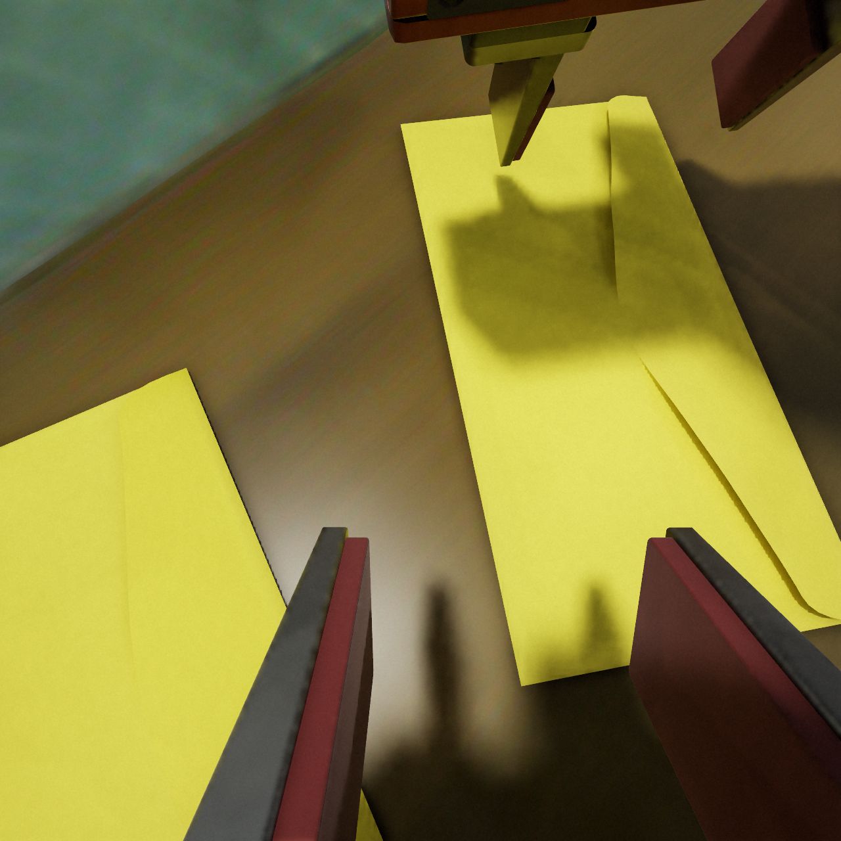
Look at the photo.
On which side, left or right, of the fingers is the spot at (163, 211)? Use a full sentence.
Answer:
In this image, the spot at (163, 211) sits on the gripper's left.
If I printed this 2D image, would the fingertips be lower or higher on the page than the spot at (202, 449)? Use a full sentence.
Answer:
The fingertips are lower in the 2D image.
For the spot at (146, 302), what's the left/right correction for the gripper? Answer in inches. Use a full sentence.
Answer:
The off-center distance of the spot at (146, 302) from the gripper centerline is 4.5 inches left.
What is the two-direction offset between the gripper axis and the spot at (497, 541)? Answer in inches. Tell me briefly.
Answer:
Move the gripper 0.5 inches right and 1.6 inches down.
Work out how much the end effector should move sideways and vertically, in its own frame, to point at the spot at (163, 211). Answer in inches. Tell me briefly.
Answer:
You'd move 4.5 inches left and 2.3 inches up.
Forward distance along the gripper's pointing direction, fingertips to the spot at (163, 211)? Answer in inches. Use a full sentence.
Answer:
The spot at (163, 211) lies ahead of the gripper tips, along the gripper axis, by 6.7 inches.
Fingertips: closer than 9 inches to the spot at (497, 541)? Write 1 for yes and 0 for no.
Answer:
1
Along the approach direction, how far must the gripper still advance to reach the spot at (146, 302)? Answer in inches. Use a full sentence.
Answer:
Along the tool axis, the spot at (146, 302) sits beyond the tool tip by 5.7 inches.
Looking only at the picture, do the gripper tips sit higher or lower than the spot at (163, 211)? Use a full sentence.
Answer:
The gripper tips are lower in the picture.
